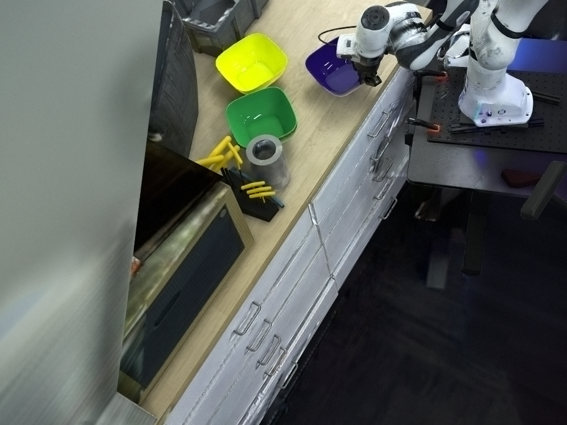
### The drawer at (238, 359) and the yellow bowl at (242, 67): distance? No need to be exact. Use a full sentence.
A straight line from the drawer at (238, 359) to the yellow bowl at (242, 67) would be 1.0 m long.

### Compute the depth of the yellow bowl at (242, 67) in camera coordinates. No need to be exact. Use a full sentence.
The yellow bowl at (242, 67) is at a depth of 2.3 m.

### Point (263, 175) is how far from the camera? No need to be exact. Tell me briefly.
Point (263, 175) has a depth from the camera of 1.9 m.

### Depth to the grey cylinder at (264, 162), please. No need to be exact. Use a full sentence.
The camera is separated from the grey cylinder at (264, 162) by 1.9 m.

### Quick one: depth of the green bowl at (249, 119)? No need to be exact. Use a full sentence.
The scene depth at the green bowl at (249, 119) is 2.1 m.

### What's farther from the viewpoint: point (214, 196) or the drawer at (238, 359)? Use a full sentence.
Of point (214, 196) and the drawer at (238, 359), the one with the larger depth is the drawer at (238, 359).

